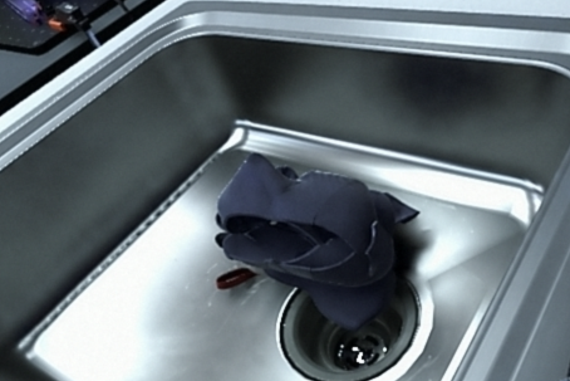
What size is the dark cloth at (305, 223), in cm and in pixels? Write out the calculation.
Real size ~ 14.9 cm
Endpoints: (231, 179), (396, 278)
Size in the image = sqrt((396 - 231)**2 + (278 - 179)**2) = 192 px
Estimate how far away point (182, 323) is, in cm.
43.7
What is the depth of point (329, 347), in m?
0.44
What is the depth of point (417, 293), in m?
0.41
